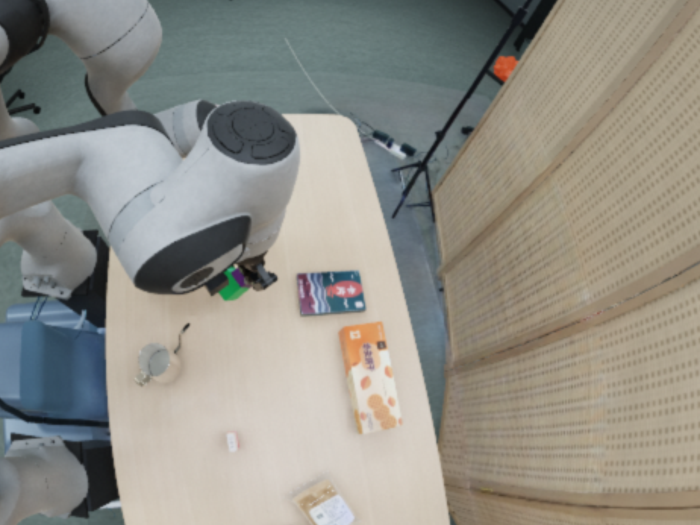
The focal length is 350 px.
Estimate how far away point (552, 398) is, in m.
0.839
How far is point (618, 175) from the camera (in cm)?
67.0
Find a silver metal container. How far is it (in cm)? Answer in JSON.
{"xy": [159, 369], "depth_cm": 66.2}
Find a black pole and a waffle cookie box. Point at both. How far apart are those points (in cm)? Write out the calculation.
Black pole: pixel (467, 96), depth ≈ 117.2 cm
Waffle cookie box: pixel (375, 355), depth ≈ 71.0 cm
Difference across the image ≈ 98.6 cm
Depth difference = 117.2 - 71.0 = 46.2 cm
Straight-line distance = √(difference across the image² + depth difference²) = √(98.6² + 46.2²) = 108.9 cm
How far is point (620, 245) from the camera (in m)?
0.678
